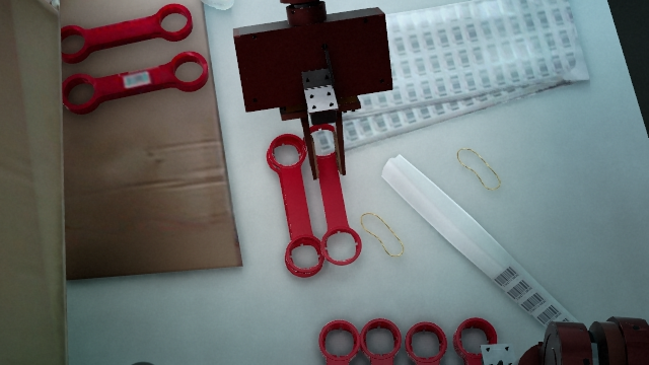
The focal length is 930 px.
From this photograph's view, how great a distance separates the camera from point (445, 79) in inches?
39.40

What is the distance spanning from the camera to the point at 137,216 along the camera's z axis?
0.947 metres

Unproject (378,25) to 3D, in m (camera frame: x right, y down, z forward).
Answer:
(0.050, -0.145, 0.866)

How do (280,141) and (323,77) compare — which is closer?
(323,77)

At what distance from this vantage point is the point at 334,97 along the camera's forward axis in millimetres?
864

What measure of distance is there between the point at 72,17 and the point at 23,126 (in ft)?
2.057

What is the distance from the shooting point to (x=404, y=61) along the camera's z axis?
100.9 cm

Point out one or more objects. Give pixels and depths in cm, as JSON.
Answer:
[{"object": "flat red bar", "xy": [333, 223], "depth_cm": 91.3}, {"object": "white barcode label strip", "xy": [434, 200], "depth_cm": 95.2}]

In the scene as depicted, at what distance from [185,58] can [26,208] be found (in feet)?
1.951

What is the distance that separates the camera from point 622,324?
1.811ft

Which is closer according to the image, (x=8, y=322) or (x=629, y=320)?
(x=8, y=322)

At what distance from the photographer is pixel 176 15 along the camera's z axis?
102.8 cm

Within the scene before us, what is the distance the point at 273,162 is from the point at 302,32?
0.523 feet

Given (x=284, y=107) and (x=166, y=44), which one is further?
(x=166, y=44)

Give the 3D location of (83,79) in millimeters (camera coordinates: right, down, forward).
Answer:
(-255, -109, 989)

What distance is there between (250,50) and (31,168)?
0.449 meters

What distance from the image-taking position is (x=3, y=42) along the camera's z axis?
17.35 inches

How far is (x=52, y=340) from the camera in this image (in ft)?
1.349
